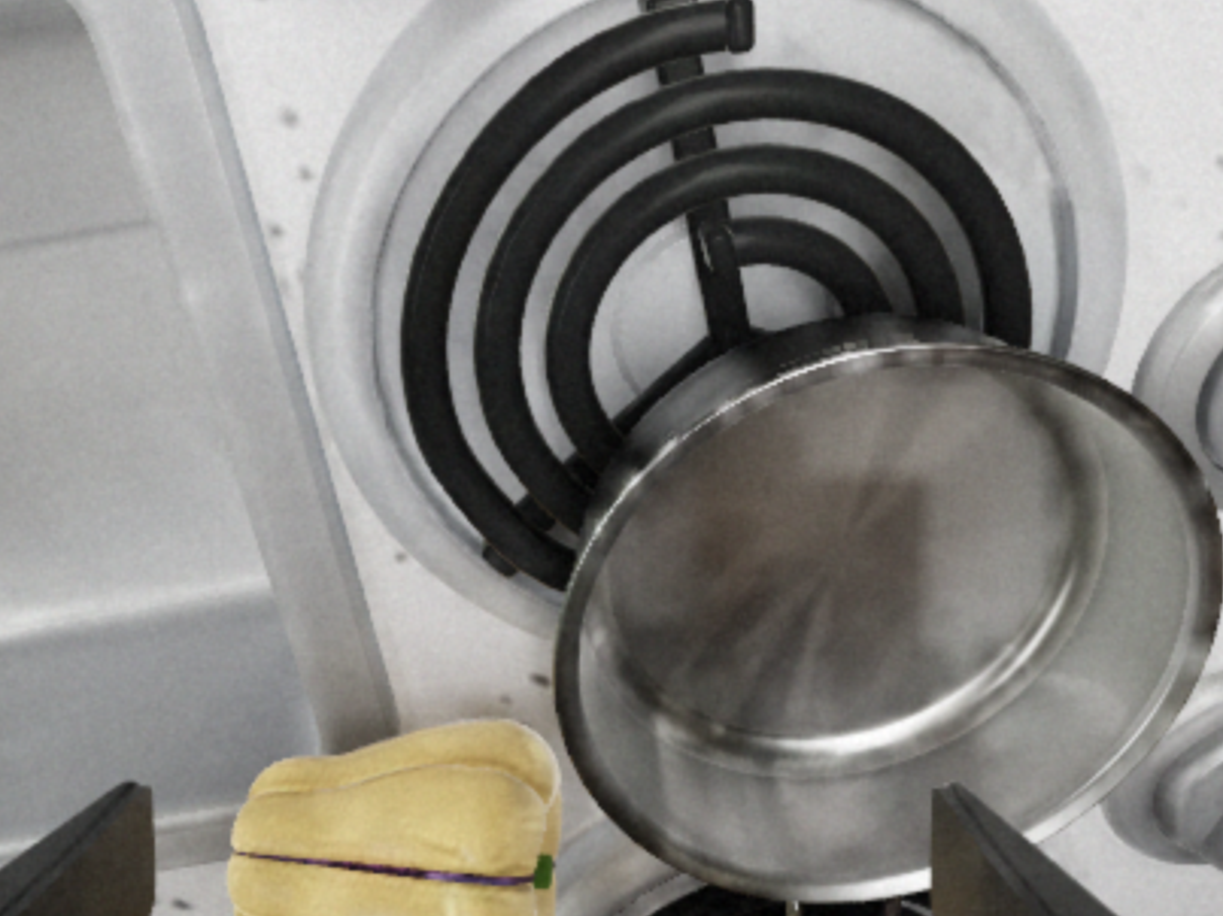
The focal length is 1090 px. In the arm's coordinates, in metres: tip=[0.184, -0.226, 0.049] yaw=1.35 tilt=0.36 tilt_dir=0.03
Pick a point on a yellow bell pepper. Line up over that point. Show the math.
Yellow bell pepper: pixel (438, 829)
Where the gripper would land: (521, 470)
Error right in the picture ≈ -0.015 m
Error up in the picture ≈ -0.053 m
Picture right, in the arm's axes = (cos(yaw), sin(yaw)) = (cos(1.35), sin(1.35)) = (0.219, 0.976)
Picture up, in the arm's axes = (-sin(yaw), cos(yaw)) = (-0.976, 0.219)
Move = error right · picture right + error up · picture up = -0.015 · (0.219, 0.976) + (-0.053) · (-0.976, 0.219) = (0.048, -0.026) m
Target = tip + move = (0.184, -0.226) + (0.048, -0.026) = (0.232, -0.252) m
Length of the move = √(0.048² + (-0.026)²) = 0.055 m
Lined up to begin with (within 0.02 m)? 0.055 ≥ 0.02, so no
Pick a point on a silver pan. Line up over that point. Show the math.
Silver pan: pixel (811, 514)
Where the gripper would land: (521, 470)
Error right in the picture ≈ 0.047 m
Error up in the picture ≈ -0.010 m
Picture right, in the arm's axes = (cos(yaw), sin(yaw)) = (cos(1.35), sin(1.35)) = (0.219, 0.976)
Picture up, in the arm's axes = (-sin(yaw), cos(yaw)) = (-0.976, 0.219)
Move = error right · picture right + error up · picture up = 0.047 · (0.219, 0.976) + (-0.010) · (-0.976, 0.219) = (0.020, 0.044) m
Target = tip + move = (0.184, -0.226) + (0.020, 0.044) = (0.204, -0.182) m
Length of the move = √(0.020² + 0.044²) = 0.048 m
Lined up to begin with (within 0.02 m)? 0.048 ≥ 0.02, so no
